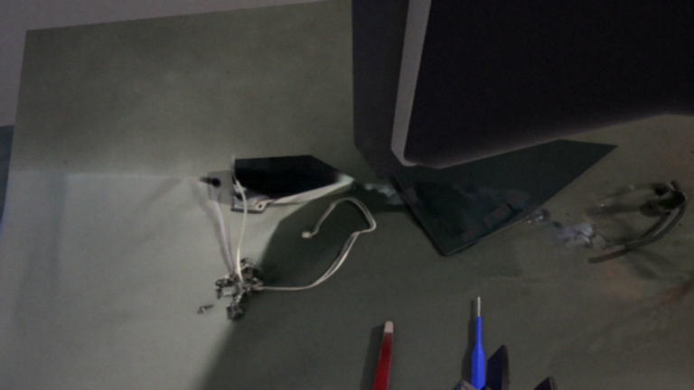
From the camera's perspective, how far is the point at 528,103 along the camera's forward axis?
36.8 cm

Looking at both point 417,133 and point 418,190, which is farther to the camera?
point 418,190

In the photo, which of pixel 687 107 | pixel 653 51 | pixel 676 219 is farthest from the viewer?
pixel 676 219

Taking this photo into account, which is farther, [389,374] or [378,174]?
[378,174]

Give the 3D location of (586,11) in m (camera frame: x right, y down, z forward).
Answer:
(0.179, -0.138, 0.287)

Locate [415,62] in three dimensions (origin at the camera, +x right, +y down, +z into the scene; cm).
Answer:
(6.9, -13.5, 39.0)

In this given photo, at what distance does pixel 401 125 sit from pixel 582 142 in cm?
36.0

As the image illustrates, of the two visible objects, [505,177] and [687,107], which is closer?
[687,107]

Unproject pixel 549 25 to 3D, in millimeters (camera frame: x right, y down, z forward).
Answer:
(159, -133, 300)

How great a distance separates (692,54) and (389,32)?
24.0 cm

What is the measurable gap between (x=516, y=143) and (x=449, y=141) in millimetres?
74

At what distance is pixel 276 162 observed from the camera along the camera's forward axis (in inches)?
23.93

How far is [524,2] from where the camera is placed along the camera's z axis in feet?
0.96

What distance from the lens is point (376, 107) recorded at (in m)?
0.47

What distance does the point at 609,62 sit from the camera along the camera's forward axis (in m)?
0.31

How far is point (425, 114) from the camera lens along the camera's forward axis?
0.44 meters

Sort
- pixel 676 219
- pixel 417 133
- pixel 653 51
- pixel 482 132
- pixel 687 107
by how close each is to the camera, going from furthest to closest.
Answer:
pixel 676 219 > pixel 417 133 > pixel 482 132 > pixel 687 107 > pixel 653 51

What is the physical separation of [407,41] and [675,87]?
0.23 meters

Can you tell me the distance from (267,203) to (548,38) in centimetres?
43.5

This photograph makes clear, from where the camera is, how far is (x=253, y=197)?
601 millimetres

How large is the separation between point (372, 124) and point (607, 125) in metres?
0.26

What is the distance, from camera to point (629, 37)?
29.2cm

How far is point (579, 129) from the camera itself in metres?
0.40
